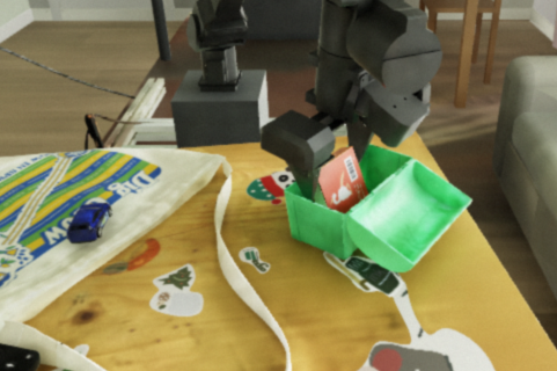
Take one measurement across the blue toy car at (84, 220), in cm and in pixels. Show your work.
Physical span ~ 3.2 cm
Edges: (74, 215), (103, 229)
Apparent span = sqrt((103 - 74)**2 + (229 - 215)**2) = 32 px
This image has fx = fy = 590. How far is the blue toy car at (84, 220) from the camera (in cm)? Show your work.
Distance from the camera = focal length * physical span / apparent span = 590 * 3.2 / 32 = 59.0 cm
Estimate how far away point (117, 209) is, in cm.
67.0
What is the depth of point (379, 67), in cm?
46.3
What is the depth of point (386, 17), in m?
0.473
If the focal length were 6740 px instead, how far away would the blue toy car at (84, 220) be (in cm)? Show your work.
Distance from the camera = focal length * physical span / apparent span = 6740 * 3.2 / 32 = 674.0 cm
